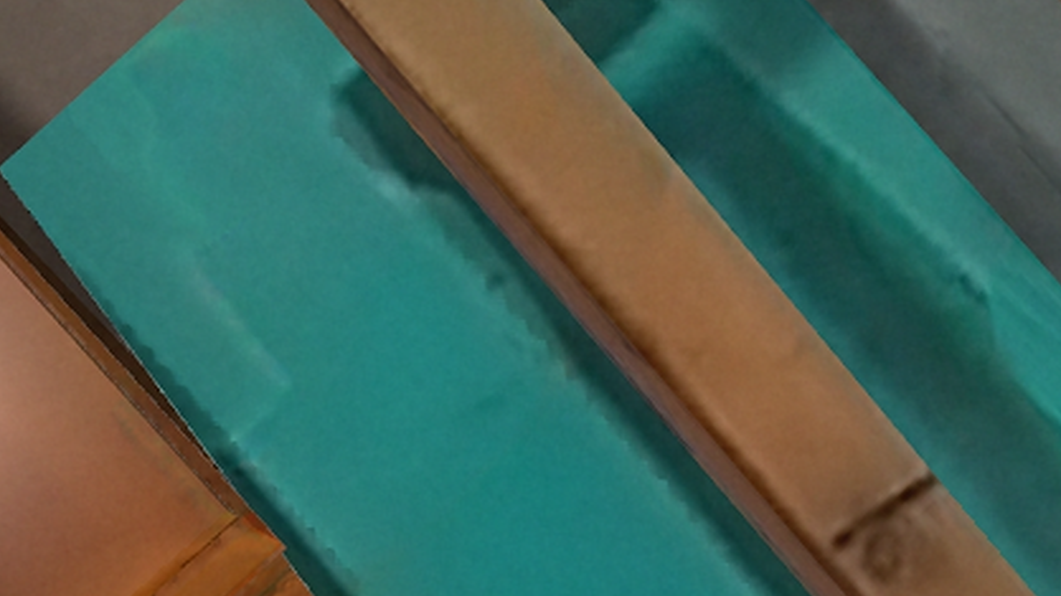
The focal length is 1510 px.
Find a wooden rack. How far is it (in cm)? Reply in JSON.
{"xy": [488, 125], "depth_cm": 35.3}
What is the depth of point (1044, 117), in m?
0.612
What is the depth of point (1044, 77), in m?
0.592
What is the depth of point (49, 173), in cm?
54.9
